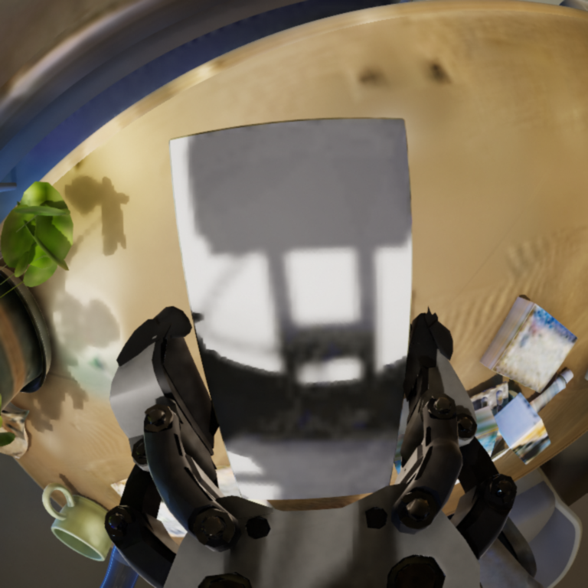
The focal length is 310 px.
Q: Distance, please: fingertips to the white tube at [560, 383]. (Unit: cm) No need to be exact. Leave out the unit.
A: 35
